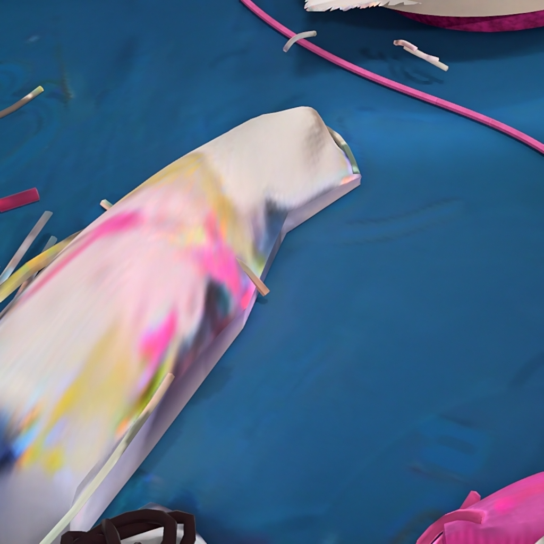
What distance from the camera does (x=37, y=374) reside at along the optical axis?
1.490 feet

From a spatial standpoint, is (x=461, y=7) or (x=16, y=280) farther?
(x=461, y=7)

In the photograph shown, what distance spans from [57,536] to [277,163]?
0.140 metres

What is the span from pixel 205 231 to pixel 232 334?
0.105ft

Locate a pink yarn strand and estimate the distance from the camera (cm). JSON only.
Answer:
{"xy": [517, 133], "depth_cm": 51.7}

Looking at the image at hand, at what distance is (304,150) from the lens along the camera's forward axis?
51.8cm

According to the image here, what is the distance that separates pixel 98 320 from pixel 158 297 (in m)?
0.019

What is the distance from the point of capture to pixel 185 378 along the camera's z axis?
1.544 feet

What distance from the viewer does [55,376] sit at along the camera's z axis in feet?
1.486

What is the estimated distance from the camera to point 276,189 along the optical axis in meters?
0.510

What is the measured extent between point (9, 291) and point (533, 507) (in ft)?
0.613

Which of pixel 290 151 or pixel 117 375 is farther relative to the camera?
pixel 290 151

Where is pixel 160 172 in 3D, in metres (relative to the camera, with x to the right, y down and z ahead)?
(-0.035, -0.031, 0.501)

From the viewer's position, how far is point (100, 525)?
0.420 meters

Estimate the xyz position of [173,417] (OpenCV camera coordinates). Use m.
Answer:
(-0.029, 0.042, 0.471)

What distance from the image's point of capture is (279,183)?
0.511m

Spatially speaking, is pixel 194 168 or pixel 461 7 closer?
pixel 194 168

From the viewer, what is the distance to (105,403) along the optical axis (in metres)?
0.451
